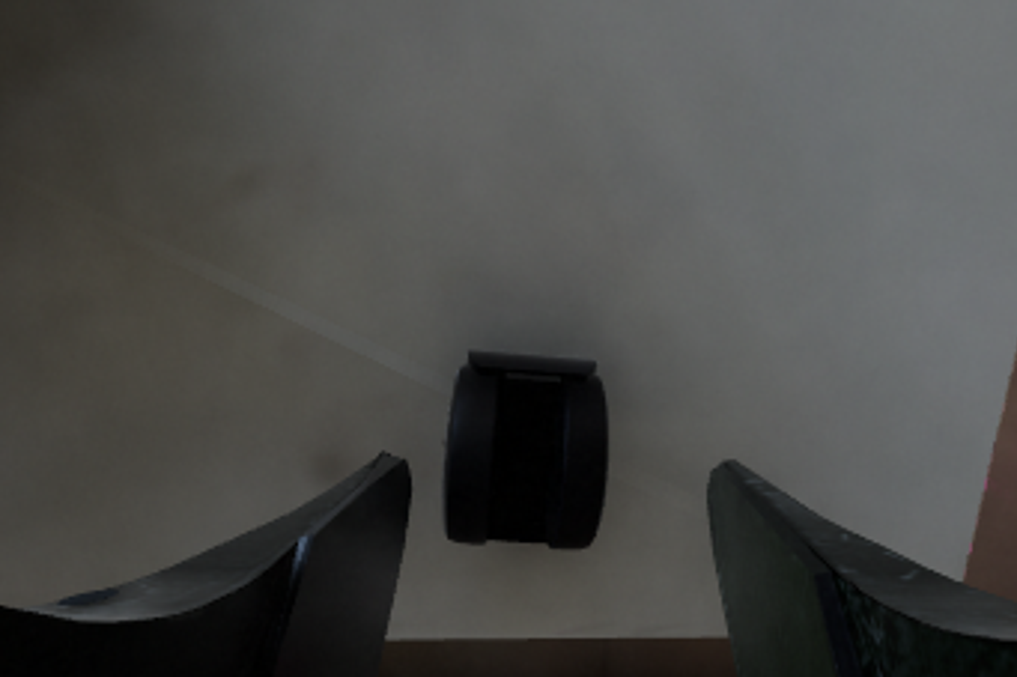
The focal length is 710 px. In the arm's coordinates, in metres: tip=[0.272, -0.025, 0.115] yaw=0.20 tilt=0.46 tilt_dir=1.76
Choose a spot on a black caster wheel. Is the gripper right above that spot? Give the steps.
Black caster wheel: at (520, 413)
Spot straight below the gripper: (555, 420)
Gap right in the picture ≈ -0.008 m
Gap up in the picture ≈ 0.003 m
Picture right, in the arm's axes = (cos(yaw), sin(yaw)) = (cos(0.20), sin(0.20)) = (0.980, 0.199)
Picture up, in the arm's axes = (-sin(yaw), cos(yaw)) = (-0.199, 0.980)
Move = gap right * picture right + gap up * picture up = -0.008 * (0.980, 0.199) + 0.003 * (-0.199, 0.980) = (-0.008, 0.001) m
Goal = tip + move = (0.272, -0.025) + (-0.008, 0.001) = (0.264, -0.024) m
Distance to move = sqrt((-0.008)^2 + 0.001^2) = 0.008 m
Lined up (within 0.02 m)? 0.008 < 0.02, so yes
